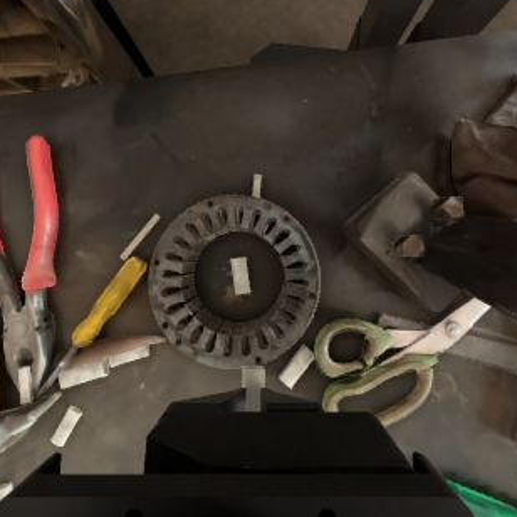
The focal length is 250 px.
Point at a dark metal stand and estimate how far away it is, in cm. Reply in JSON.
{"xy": [388, 224], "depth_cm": 19.9}
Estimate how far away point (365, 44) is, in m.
0.37
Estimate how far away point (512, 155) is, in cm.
20.5
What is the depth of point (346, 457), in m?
0.06
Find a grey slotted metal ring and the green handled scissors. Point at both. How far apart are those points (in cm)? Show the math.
Grey slotted metal ring: at (229, 351), depth ≈ 19.2 cm
Green handled scissors: at (420, 343), depth ≈ 20.2 cm
Offset across the image ≈ 15.3 cm
Depth offset = 20.2 - 19.2 = 1.0 cm
Distance = √(offset across the image² + depth offset²) = √(15.3² + 1.0²) = 15.3 cm
